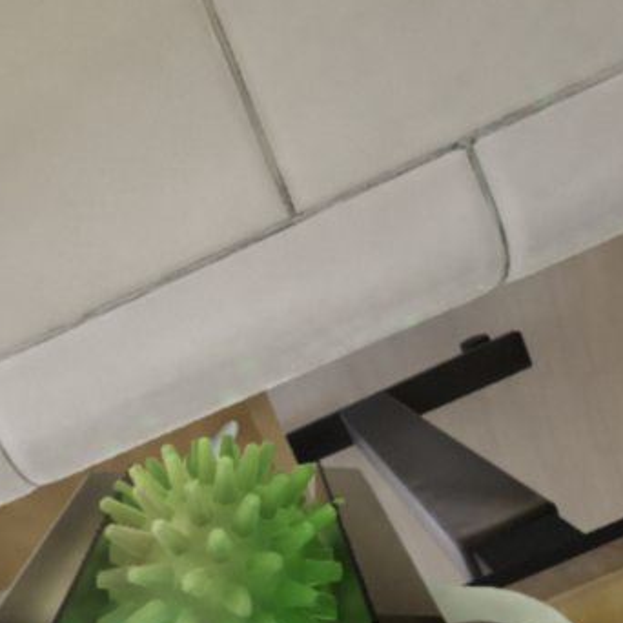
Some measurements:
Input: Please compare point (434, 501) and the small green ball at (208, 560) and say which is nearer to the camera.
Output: small green ball at (208, 560)
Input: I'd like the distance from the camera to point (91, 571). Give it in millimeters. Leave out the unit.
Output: 49
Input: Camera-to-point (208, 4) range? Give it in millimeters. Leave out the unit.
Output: 154
